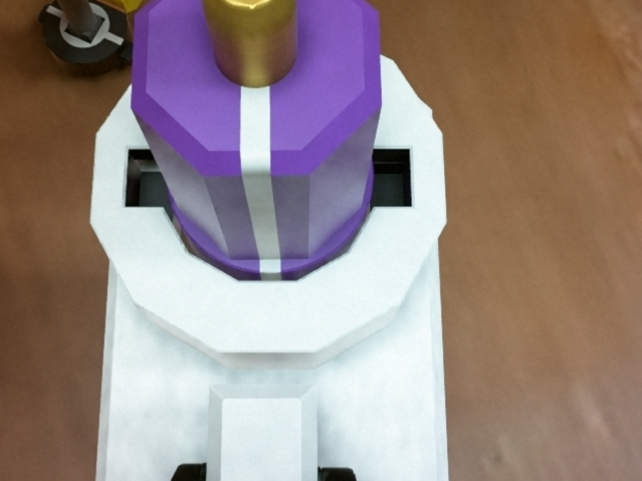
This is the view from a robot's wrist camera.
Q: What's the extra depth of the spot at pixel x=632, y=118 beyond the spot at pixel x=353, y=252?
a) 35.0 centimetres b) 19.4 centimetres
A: b
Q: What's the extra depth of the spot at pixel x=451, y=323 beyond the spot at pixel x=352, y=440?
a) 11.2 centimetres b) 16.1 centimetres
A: b
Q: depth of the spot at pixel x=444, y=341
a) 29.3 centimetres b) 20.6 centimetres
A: a
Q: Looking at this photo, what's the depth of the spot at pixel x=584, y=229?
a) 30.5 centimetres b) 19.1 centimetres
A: a
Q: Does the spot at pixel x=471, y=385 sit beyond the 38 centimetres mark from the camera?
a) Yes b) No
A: b
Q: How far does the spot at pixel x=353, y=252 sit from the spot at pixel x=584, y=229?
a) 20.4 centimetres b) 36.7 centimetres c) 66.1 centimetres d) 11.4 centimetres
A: a
